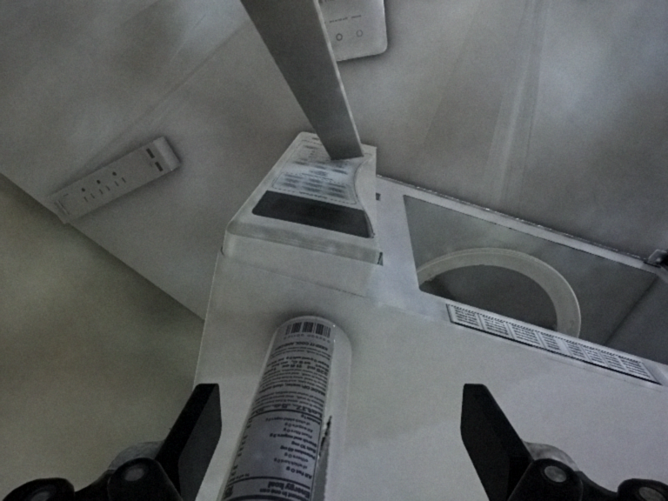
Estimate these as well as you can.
the surface at (223, 204) depth beyond the silver can at pixel (283, 439) - 15.7 inches.
viewer distance to the surface at (260, 328) - 11.5 inches.
distance camera to the white desk lamp at pixel (297, 53) - 9.1 inches.
the white power strip at pixel (82, 198) depth estimate - 22.5 inches.
the surface at (571, 150) distance from lens - 20.1 inches.
true distance the white power strip at pixel (82, 198) to the silver can at pixel (283, 439) - 20.8 inches.
the surface at (87, 321) depth (from camera) - 22.8 inches.
